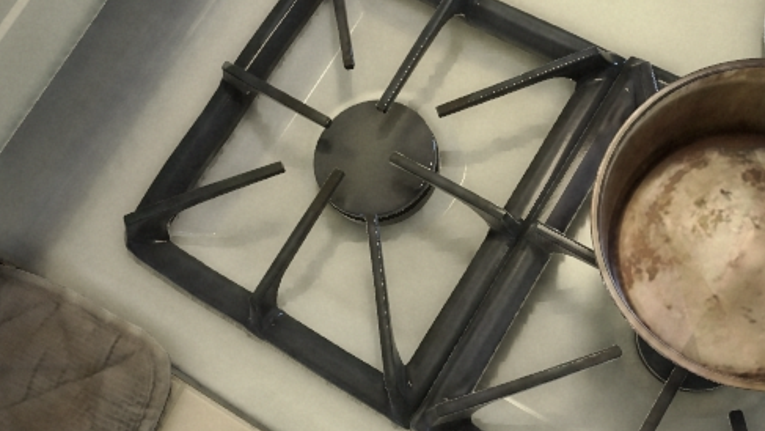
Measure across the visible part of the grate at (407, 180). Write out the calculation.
True size ≈ 21.8 cm
Edge pixels: (223, 70), (516, 245)
Size in pixels = √((516 - 223)² + (245 - 70)²) = 341 px
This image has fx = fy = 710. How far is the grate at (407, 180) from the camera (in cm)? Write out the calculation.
Depth = focal length · true size / size in pixels = 710 · 21.8 / 341 = 45.4 cm
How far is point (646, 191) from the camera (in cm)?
39.4
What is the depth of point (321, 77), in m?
0.504
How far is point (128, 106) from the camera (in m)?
0.479
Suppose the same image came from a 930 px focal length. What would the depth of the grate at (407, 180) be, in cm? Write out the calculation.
Depth = focal length · true size / size in pixels = 930 · 21.8 / 341 = 59.5 cm
